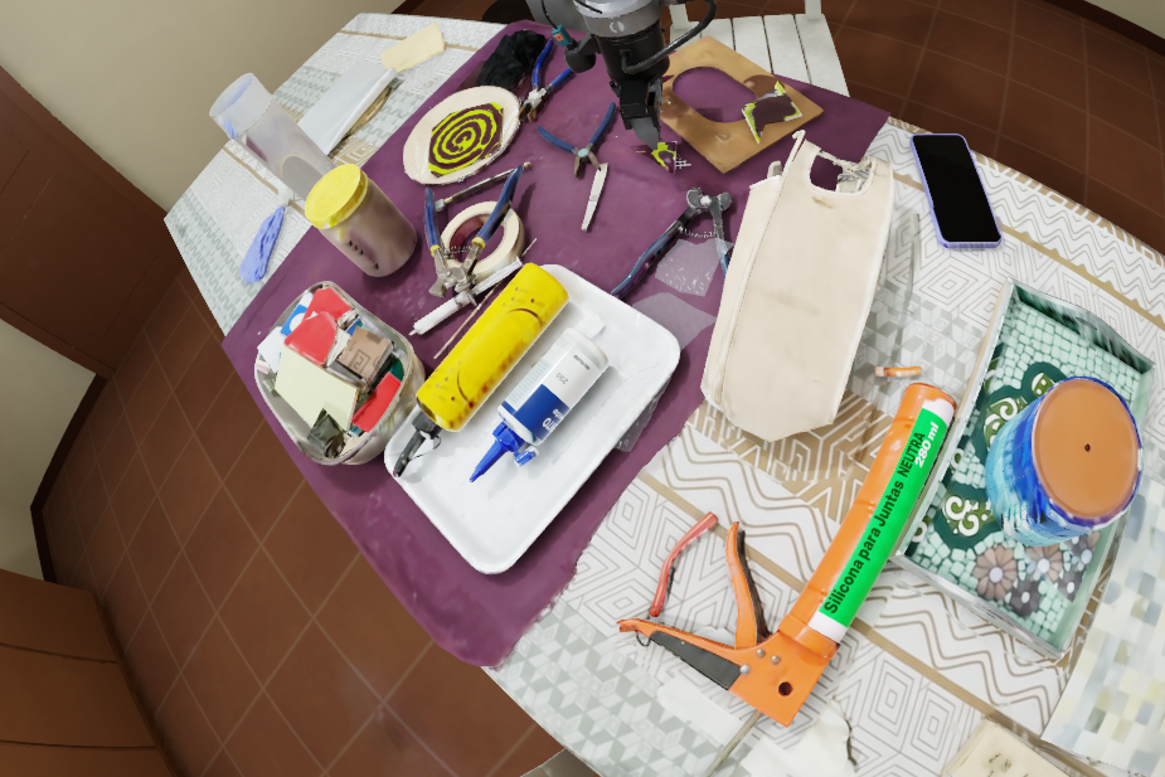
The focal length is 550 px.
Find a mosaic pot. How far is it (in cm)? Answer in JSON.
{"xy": [1093, 466], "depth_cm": 25.2}
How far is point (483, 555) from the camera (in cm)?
48.1
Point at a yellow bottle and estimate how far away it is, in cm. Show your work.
Position in the image: (460, 393)
Edge pixels: (432, 419), (552, 276)
Span in pixels = sqrt((552 - 432)^2 + (419 - 276)^2) = 187 px
Physical span: about 18.3 cm
Depth = focal length * physical span / span in pixels = 550 * 18.3 / 187 = 53.8 cm
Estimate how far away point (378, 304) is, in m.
0.697
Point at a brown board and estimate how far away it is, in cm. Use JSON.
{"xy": [675, 113], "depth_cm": 66.5}
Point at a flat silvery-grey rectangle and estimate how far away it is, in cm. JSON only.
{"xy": [352, 100], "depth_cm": 95.8}
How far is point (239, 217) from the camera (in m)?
0.962
